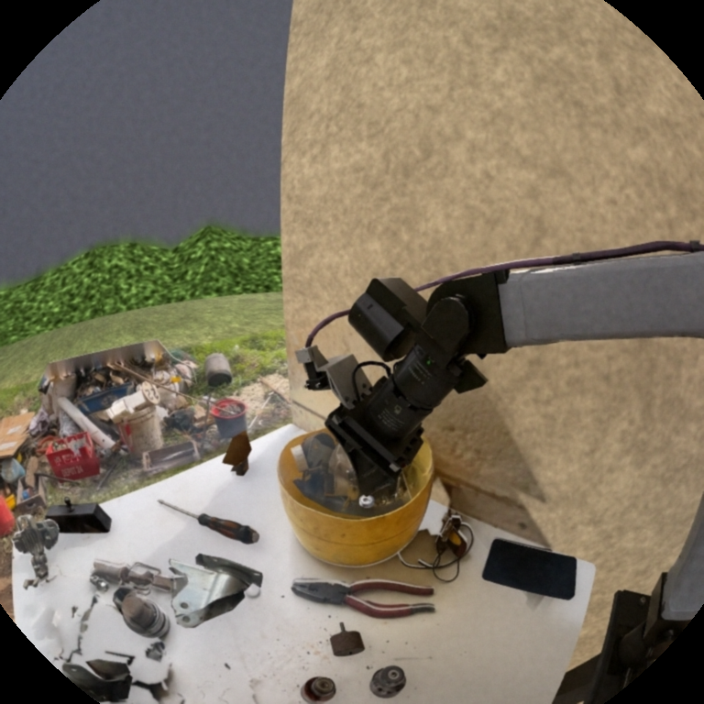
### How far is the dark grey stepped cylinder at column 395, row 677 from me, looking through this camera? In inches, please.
It's roughly 6.6 in from the lens.

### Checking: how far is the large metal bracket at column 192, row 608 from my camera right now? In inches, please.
The large metal bracket at column 192, row 608 sits about 8.0 in away.

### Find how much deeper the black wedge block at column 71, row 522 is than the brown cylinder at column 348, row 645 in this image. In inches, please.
Roughly 3.1 in farther from the camera.

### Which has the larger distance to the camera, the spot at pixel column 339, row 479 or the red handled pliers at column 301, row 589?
The spot at pixel column 339, row 479, by depth.

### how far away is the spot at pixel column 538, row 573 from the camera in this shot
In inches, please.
Roughly 11.6 in from the viewpoint.

